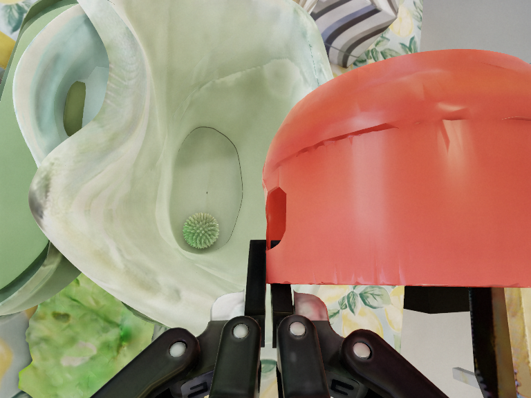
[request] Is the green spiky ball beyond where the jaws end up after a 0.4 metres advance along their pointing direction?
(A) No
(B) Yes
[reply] (A)
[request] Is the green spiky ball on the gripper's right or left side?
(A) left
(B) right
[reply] (A)
